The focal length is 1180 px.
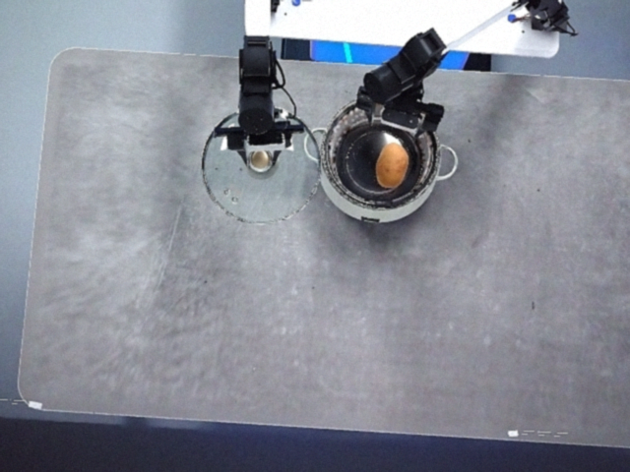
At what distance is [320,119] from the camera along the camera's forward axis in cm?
249.0

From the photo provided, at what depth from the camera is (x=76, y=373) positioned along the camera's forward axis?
7.837 feet

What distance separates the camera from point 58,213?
2.448 metres

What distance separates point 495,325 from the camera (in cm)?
241.4

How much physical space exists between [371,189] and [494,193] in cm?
26.5

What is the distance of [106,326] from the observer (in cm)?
240.6

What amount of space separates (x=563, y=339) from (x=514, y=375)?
4.96 inches

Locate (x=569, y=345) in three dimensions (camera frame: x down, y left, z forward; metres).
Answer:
(0.225, -0.521, 2.408)

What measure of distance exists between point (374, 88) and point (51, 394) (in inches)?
35.71

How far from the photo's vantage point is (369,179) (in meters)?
2.417

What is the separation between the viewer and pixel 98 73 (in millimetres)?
2504

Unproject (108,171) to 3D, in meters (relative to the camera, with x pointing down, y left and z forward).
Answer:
(-0.135, 0.432, 2.466)

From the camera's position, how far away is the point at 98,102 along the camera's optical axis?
249.2 cm

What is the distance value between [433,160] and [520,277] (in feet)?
1.033
